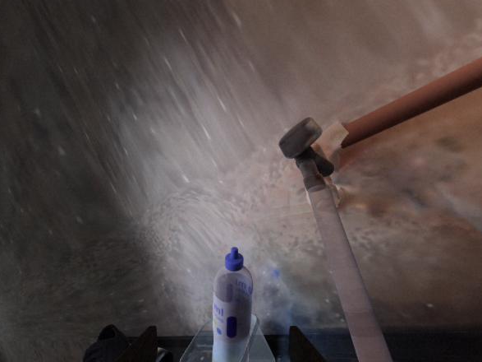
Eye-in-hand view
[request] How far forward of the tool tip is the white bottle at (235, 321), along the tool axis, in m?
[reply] 0.175 meters
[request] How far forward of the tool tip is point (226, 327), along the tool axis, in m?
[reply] 0.177 meters
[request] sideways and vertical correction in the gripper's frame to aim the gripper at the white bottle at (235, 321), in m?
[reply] right by 0.010 meters and down by 0.177 meters
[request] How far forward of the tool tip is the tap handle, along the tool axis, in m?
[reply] 0.095 meters
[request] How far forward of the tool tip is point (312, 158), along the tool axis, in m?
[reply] 0.103 meters
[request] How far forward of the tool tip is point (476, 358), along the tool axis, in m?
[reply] 0.116 meters
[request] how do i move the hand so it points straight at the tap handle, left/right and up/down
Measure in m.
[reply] right by 0.060 meters and up by 0.079 meters
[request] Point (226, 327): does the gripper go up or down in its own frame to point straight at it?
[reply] down
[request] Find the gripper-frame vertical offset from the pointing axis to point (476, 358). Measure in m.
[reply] down by 0.162 meters
